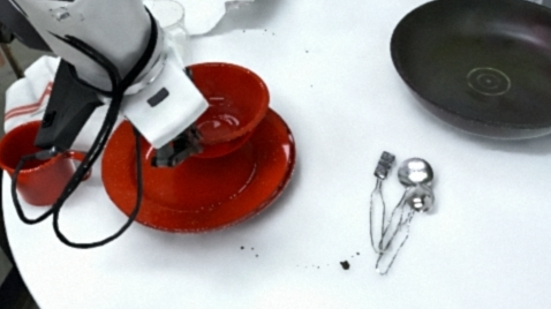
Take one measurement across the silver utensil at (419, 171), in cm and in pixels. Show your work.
True span ≈ 4.5 cm
Edge pixels: (397, 175), (432, 169)
Span in the image = sqrt((432 - 397)^2 + (175 - 169)^2) = 36 px
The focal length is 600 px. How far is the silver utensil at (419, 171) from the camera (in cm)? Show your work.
Distance from the camera = focal length * true span / span in the image = 600 * 4.5 / 36 = 75.0 cm
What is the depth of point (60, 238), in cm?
57.1
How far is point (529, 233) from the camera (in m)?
0.736
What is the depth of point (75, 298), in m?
0.704
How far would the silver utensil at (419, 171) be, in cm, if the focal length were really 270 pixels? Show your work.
Distance from the camera = focal length * true span / span in the image = 270 * 4.5 / 36 = 33.8 cm
